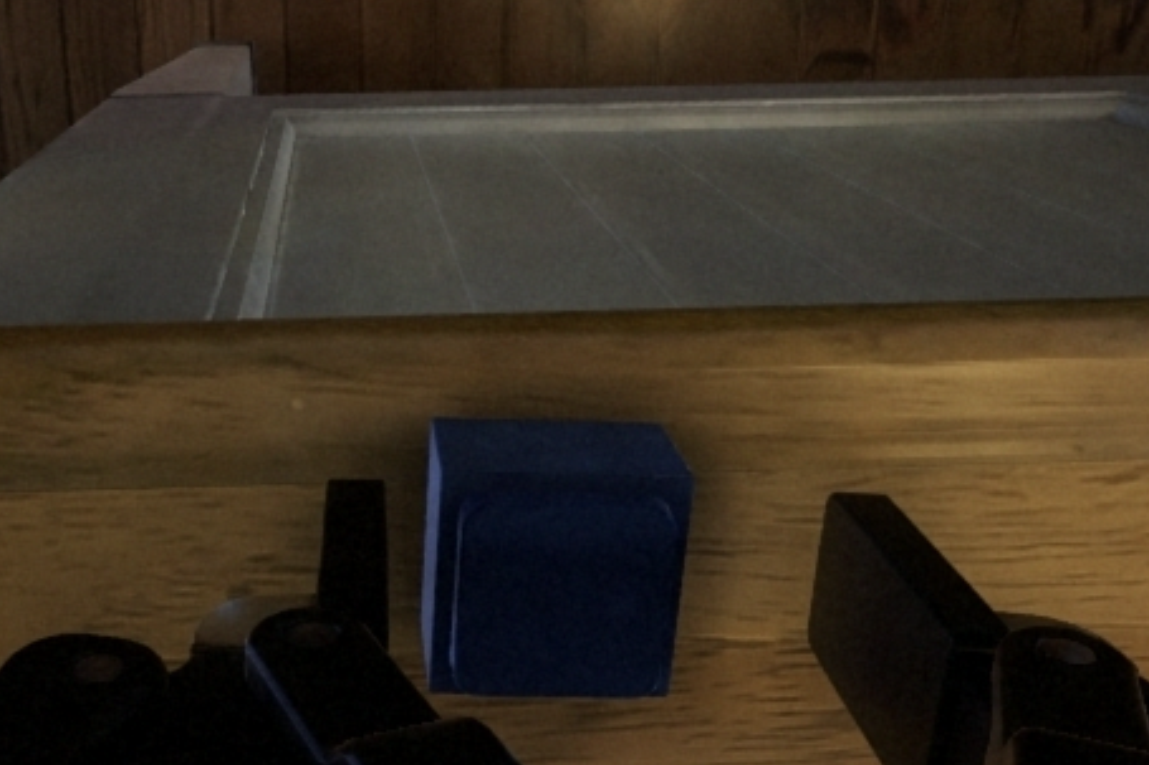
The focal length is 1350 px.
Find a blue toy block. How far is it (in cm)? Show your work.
Position in the image: (531, 571)
Edge pixels: (554, 696), (561, 421)
Size in pixels = √((561 - 554)² + (696 - 421)²) = 275 px
Real size ≈ 3.6 cm
Distance from the camera = focal length · real size / size in pixels = 1350 · 3.6 / 275 = 17.7 cm
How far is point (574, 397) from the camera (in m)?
0.188
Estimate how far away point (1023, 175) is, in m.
0.499
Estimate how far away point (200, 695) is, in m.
0.121
